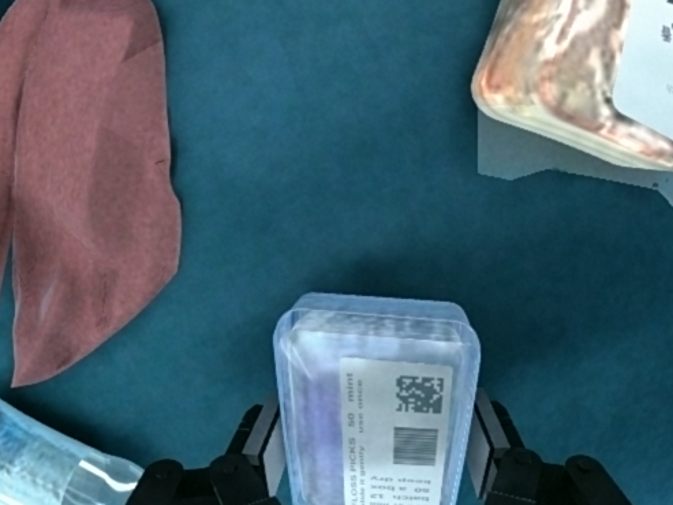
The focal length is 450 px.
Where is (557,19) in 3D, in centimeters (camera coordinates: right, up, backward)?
(5.8, 6.4, -9.8)

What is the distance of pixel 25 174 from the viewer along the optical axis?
15.2 centimetres

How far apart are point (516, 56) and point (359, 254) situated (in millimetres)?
89

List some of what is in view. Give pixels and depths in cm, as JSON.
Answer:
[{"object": "clear plastic box", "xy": [397, 426], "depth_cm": 12.9}, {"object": "packaged bread", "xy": [590, 4], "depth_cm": 9.1}, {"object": "reddish cloth", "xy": [103, 190], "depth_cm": 14.7}]

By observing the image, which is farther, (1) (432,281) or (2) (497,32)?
(1) (432,281)

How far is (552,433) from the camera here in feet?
0.606

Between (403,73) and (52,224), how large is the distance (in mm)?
150

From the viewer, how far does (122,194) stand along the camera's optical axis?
0.154 meters

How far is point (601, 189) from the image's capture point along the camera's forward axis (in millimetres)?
155

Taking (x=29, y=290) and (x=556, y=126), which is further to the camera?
(x=29, y=290)

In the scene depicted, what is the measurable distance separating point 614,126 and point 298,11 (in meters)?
0.111

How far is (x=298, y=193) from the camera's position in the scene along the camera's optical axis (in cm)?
16.1

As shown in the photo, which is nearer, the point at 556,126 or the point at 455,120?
the point at 556,126

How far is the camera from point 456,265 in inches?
6.52

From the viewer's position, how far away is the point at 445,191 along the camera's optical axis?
0.159m

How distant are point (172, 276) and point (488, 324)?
0.129 metres

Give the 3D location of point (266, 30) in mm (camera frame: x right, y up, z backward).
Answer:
(-25, 80, -146)

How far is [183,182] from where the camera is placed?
16.1 centimetres
